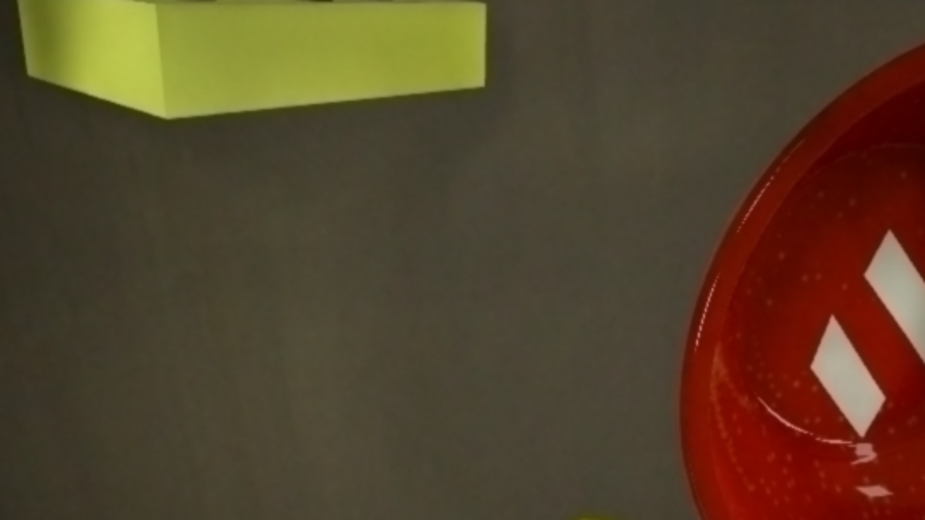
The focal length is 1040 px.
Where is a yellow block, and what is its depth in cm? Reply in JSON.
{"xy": [164, 72], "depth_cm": 16.7}
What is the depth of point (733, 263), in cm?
21.9
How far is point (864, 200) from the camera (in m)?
0.285
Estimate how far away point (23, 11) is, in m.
0.209
